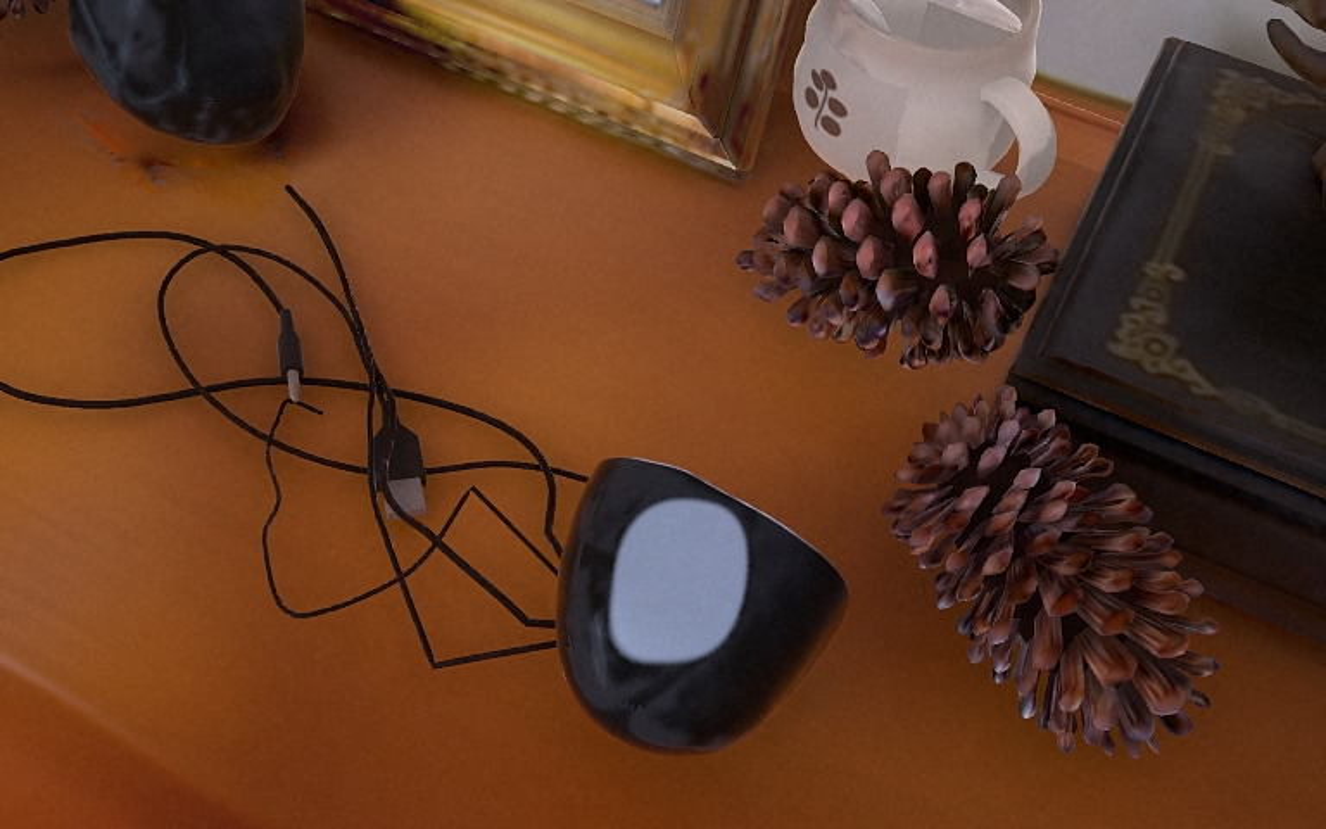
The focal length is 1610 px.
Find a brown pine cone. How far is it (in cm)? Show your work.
Location: (1117, 631)
Endpoints: (939, 417), (1165, 730)
Size in pixels = √((1165 - 939)² + (730 - 417)²) = 386 px
Actual size ≈ 10.5 cm
Distance from the camera = focal length · actual size / size in pixels = 1610 · 10.5 / 386 = 43.8 cm
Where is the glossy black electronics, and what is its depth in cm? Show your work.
Location: (650, 541)
Endpoints: (561, 555), (799, 685)
Size in pixels = √((799 - 561)² + (685 - 555)²) = 271 px
Actual size ≈ 7.2 cm
Distance from the camera = focal length · actual size / size in pixels = 1610 · 7.2 / 271 = 42.8 cm
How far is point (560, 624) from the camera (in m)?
0.42
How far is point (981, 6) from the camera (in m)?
0.53
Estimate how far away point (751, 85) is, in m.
0.60
